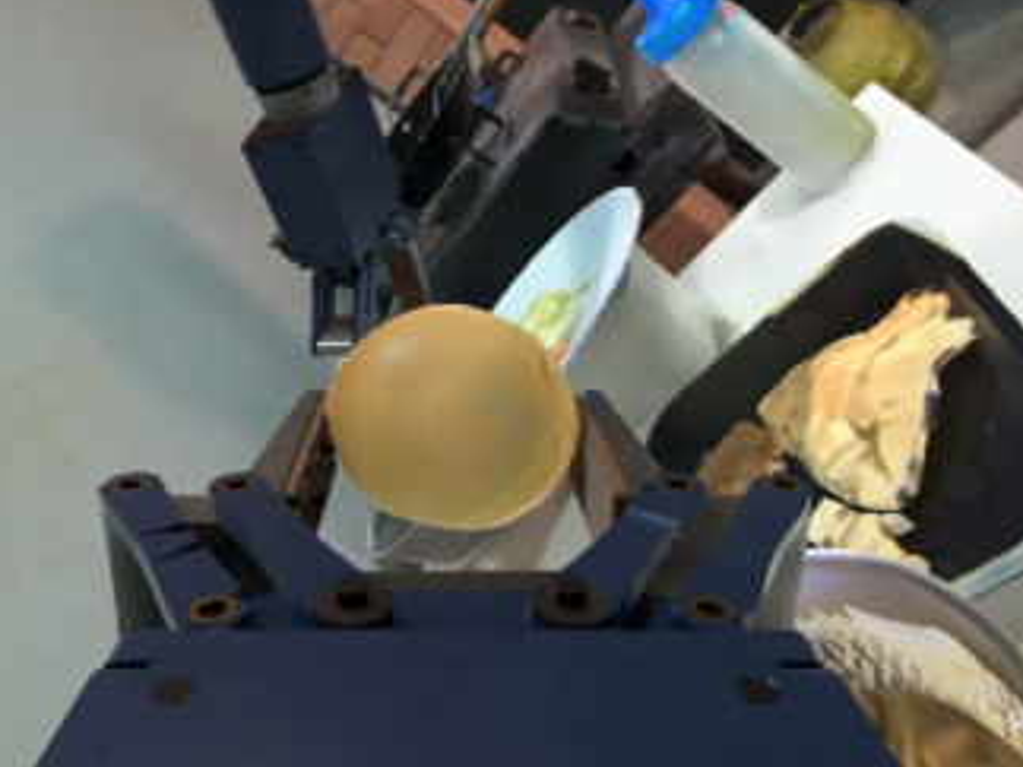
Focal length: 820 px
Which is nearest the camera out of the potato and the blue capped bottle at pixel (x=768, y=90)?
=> The potato
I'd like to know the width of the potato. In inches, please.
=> Roughly 2.1 inches
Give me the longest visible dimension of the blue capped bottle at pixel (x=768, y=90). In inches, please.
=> Roughly 5.8 inches
